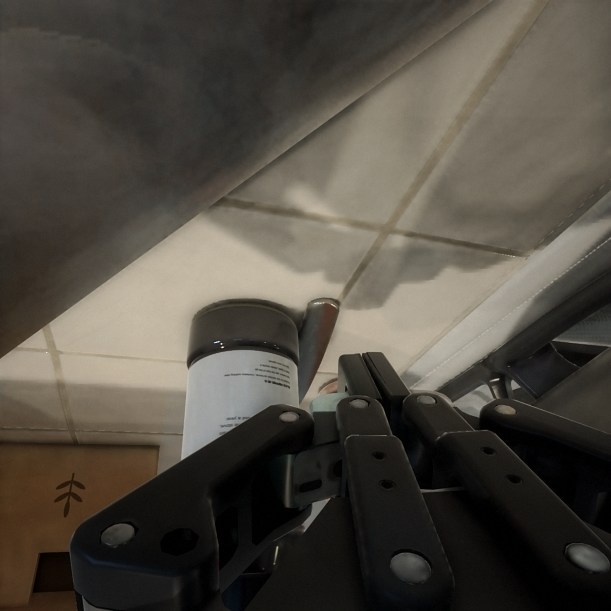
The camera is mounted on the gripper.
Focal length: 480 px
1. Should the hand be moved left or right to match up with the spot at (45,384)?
Relative to the end effector, the spot at (45,384) falls on the left.
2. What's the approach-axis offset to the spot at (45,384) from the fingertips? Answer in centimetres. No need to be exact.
The spot at (45,384) lies ahead of the gripper tips, along the gripper axis, by 8 cm.
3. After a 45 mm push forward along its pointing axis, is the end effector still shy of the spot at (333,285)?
no
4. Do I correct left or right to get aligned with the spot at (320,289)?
From the hand's current position, the spot at (320,289) is to the left.
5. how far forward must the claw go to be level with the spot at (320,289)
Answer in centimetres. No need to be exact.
The forward distance from the fingertips along the gripper's pointing direction to the spot at (320,289) is 2 cm.
